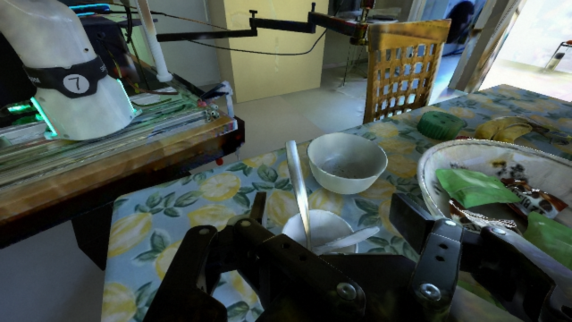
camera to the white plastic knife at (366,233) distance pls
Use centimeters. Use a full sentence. Relative to the camera, the white plastic knife at (366,233) sits at a depth of 22.0 centimeters.
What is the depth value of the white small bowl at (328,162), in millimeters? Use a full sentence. From the lens, the white small bowl at (328,162) is about 493 millimeters away.
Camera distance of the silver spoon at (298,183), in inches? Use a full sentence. In camera coordinates, the silver spoon at (298,183) has a depth of 10.8 inches.
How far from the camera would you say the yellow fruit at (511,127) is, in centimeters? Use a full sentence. In this image, the depth of the yellow fruit at (511,127) is roughly 56.5 centimeters.
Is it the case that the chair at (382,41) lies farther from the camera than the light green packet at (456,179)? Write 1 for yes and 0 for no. 1
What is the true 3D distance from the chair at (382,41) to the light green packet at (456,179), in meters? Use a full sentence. The estimated distance from the light green packet at (456,179) to the chair at (382,41) is 0.629 meters.
